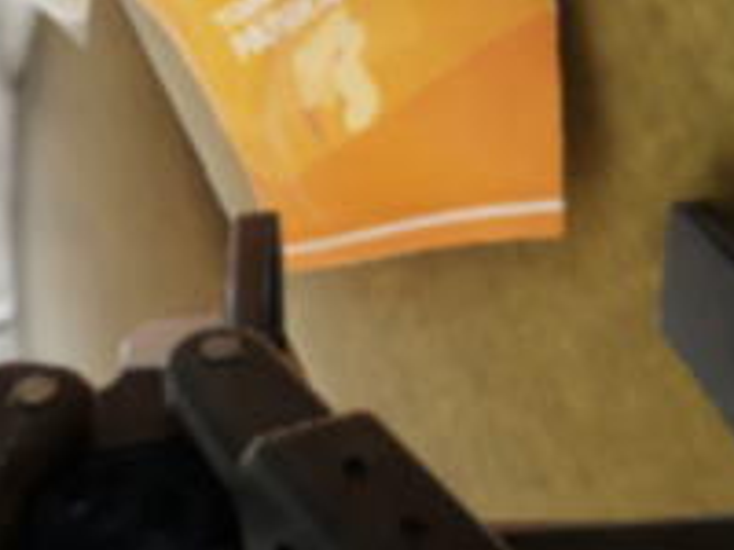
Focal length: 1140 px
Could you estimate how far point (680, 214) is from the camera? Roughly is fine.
16 cm
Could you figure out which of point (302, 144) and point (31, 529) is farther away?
point (302, 144)
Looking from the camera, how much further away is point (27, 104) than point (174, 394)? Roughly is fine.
50 cm
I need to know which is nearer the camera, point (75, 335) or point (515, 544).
point (515, 544)
